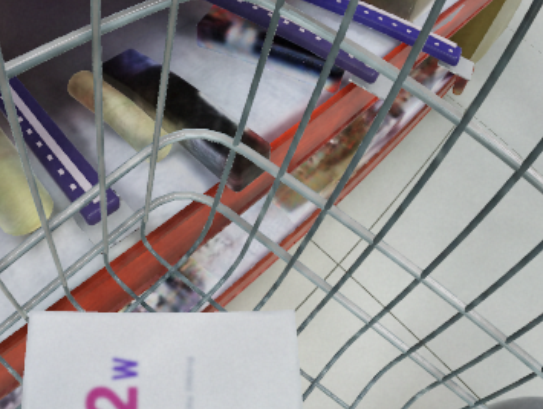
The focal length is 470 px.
point (87, 167) vs point (314, 20), which is further away Answer: point (87, 167)
which one is more distant point (120, 354) or point (380, 14) Answer: point (380, 14)
Please determine whether point (292, 179) is closer to the camera than point (43, 48). Answer: nope
Distance of point (25, 206) from camera < 510 millimetres? Answer: yep
Give the 3D distance separating point (380, 14) and point (43, 48). Use millimetres. Write numbers in words. Answer: four hundred thirty-three millimetres
